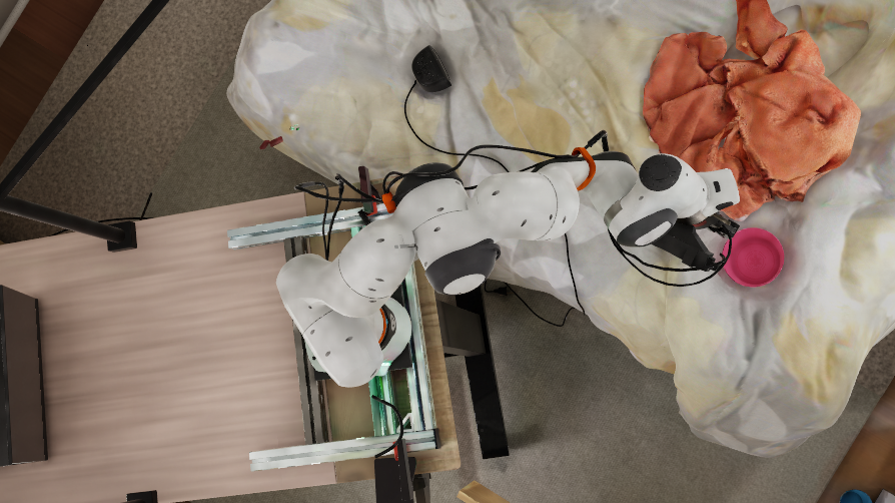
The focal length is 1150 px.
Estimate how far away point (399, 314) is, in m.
2.318
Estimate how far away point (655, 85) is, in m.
2.439
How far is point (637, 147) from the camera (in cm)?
241.1
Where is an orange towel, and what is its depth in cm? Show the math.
Position in the image: (693, 99)
Endpoints: (692, 32), (804, 198)
Apparent size = sqrt((804 - 692)**2 + (198 - 32)**2) = 200 px
Physical size ~ 41.7 cm
Depth = focal length * physical size / apparent size = 1150 * 41.7 / 200 = 239.8 cm
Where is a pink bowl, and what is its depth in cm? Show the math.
Position in the image: (753, 263)
Endpoints: (747, 286), (764, 229)
Apparent size = sqrt((764 - 747)**2 + (286 - 229)**2) = 59 px
Physical size ~ 11.9 cm
Depth = focal length * physical size / apparent size = 1150 * 11.9 / 59 = 231.9 cm
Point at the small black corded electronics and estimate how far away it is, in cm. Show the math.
Position in the image: (425, 69)
Endpoints: (419, 52), (438, 91)
Apparent size = sqrt((438 - 419)**2 + (91 - 52)**2) = 43 px
Physical size ~ 9.7 cm
Depth = focal length * physical size / apparent size = 1150 * 9.7 / 43 = 259.4 cm
